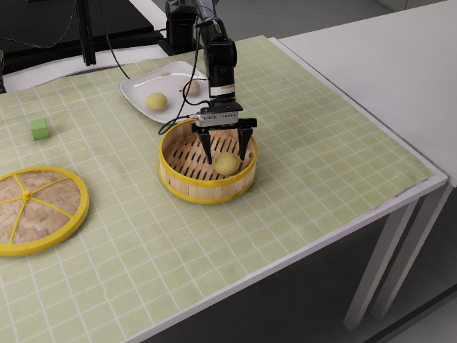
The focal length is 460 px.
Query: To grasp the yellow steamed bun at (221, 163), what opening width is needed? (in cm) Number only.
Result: 5.4
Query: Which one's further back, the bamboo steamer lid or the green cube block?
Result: green cube block
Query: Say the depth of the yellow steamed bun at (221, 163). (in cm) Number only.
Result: 99.5
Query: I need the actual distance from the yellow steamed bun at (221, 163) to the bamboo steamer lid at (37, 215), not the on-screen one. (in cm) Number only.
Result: 37.2
